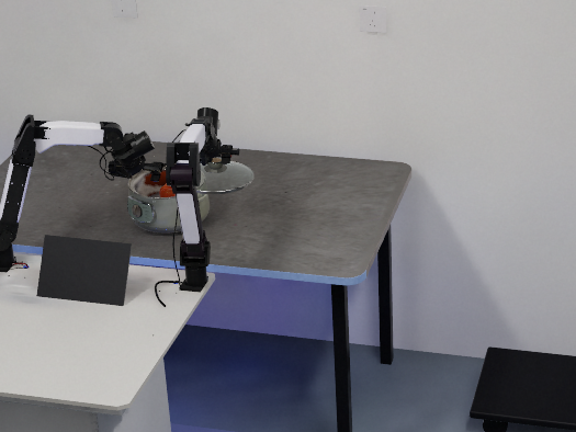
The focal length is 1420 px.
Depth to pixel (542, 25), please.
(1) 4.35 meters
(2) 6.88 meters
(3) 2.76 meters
(1) 4.35 meters
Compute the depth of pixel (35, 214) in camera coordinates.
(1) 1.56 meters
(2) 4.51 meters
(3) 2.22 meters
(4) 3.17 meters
(2) 4.51 meters
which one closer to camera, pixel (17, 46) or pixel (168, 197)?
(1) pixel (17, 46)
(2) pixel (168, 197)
(2) pixel (168, 197)
